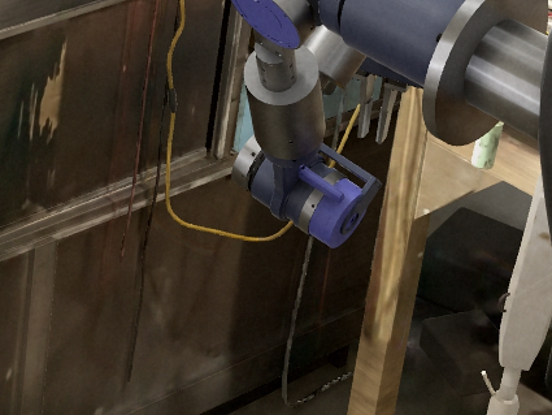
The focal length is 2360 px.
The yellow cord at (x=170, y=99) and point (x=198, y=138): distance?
0.17 meters

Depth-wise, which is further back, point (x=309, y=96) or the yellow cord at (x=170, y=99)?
the yellow cord at (x=170, y=99)

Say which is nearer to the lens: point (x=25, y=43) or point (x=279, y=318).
point (x=25, y=43)

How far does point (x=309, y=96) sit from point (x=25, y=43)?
0.79 meters

